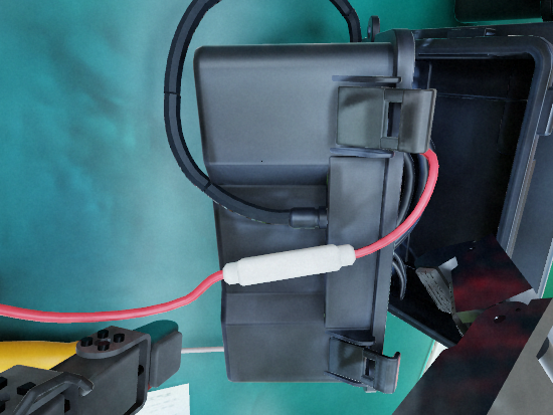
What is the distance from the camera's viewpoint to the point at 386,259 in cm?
15.1

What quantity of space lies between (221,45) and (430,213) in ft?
0.55

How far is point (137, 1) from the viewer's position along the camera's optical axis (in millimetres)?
195

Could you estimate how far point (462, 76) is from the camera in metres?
0.20

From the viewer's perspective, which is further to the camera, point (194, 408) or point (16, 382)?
point (194, 408)

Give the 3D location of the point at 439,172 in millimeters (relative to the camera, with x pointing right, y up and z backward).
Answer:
(103, 22, -220)

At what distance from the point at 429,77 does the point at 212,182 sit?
0.15 meters

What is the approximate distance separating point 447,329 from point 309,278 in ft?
0.37

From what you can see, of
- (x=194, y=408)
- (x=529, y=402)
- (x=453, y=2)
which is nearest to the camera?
(x=529, y=402)

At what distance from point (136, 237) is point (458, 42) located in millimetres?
211

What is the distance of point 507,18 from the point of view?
20.9 centimetres

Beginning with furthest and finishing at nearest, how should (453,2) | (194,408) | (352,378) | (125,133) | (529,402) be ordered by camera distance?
(194,408) > (453,2) > (125,133) > (352,378) > (529,402)

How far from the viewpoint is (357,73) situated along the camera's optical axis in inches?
5.09

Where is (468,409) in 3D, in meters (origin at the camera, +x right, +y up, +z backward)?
(0.034, -0.036, -0.060)

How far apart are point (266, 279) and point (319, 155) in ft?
0.17

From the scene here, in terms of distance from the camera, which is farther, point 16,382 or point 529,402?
point 16,382

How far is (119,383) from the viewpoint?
5.43 inches

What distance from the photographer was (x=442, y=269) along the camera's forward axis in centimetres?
13.2

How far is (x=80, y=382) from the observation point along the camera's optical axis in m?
0.11

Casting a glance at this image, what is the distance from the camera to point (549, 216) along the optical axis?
194 mm

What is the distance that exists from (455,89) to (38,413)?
227 mm

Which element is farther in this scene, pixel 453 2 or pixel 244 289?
pixel 453 2

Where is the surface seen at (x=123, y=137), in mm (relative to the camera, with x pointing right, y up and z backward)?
(-84, 39, -215)
